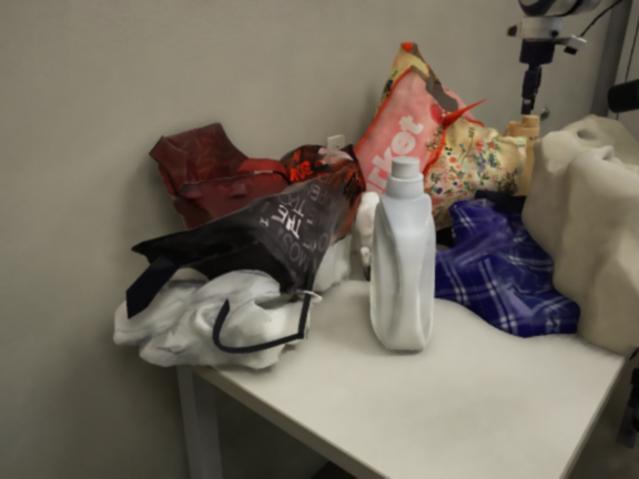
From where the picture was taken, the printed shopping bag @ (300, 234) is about 33.0 inches away.
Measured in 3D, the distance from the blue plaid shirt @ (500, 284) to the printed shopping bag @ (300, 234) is 15.1 inches.
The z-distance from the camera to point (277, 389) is 31.1 inches.
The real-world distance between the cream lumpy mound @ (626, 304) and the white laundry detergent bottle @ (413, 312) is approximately 13.0 inches.
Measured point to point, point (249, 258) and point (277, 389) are 7.9 inches apart.
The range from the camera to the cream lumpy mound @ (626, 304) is 33.5 inches.
